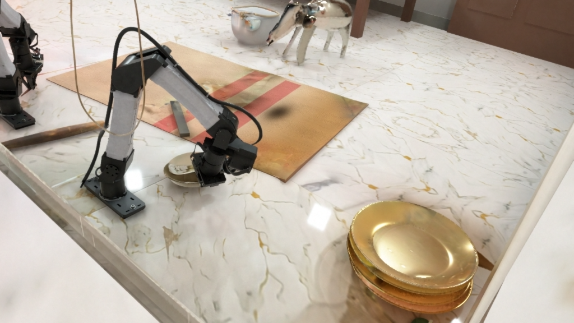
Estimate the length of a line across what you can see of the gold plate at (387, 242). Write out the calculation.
Actual size ≈ 30.9 cm
Opposite edges: (352, 220), (476, 269)
Apparent size = √((476 − 352)² + (269 − 220)²) = 133 px
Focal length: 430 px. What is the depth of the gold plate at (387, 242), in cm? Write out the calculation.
Distance from the camera = focal length × actual size / apparent size = 430 × 30.9 / 133 = 99.9 cm
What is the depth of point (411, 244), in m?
1.082
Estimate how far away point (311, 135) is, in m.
1.612
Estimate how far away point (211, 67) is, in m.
2.061
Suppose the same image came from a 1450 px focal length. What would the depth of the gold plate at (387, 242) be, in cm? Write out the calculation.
Distance from the camera = focal length × actual size / apparent size = 1450 × 30.9 / 133 = 336.9 cm
